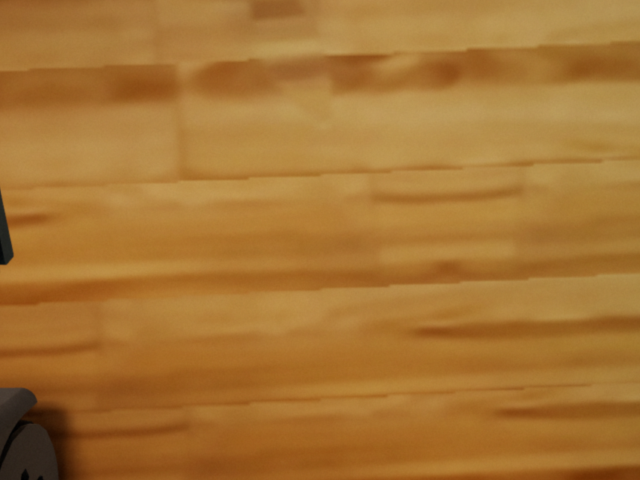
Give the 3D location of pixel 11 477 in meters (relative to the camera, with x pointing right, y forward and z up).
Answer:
(-0.201, 0.512, -0.155)

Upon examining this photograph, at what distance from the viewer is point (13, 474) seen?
1.693 feet

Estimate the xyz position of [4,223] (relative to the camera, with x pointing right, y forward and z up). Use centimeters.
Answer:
(-3.7, 9.2, 0.2)

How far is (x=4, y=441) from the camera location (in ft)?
1.629

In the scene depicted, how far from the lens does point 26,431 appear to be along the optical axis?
539 mm

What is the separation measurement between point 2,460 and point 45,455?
0.079 meters

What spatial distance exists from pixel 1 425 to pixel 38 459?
7.8 cm

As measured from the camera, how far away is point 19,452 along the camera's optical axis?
0.525 m

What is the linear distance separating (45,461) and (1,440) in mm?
92

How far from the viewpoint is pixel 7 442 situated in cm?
51.4

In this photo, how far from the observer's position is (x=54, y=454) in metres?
0.598

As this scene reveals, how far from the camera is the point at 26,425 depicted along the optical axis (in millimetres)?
539

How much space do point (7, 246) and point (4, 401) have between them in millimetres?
478

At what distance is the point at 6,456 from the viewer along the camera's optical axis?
50.4 cm

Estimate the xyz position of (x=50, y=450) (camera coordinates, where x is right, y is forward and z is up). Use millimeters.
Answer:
(-201, 588, -157)

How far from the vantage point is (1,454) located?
1.609ft
